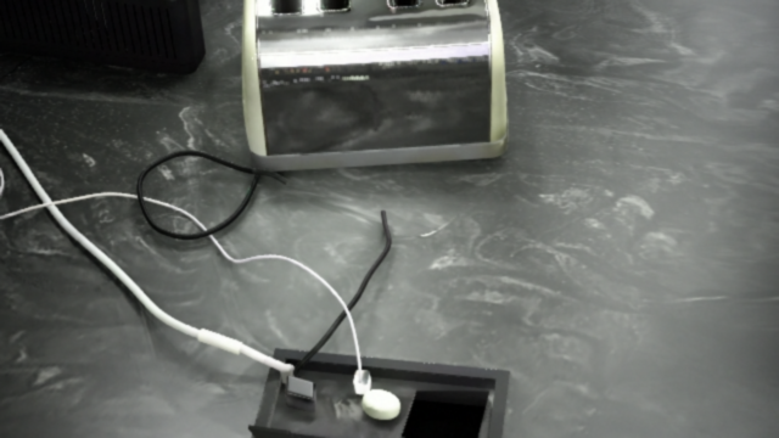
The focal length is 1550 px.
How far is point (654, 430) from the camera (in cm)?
140.5
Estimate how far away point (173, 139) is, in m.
1.721
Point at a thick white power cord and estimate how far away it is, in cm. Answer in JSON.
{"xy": [211, 338], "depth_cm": 145.0}
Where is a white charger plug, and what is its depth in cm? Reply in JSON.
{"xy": [386, 406], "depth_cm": 142.5}
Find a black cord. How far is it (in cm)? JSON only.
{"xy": [158, 162], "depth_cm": 165.2}
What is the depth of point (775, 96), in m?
1.750
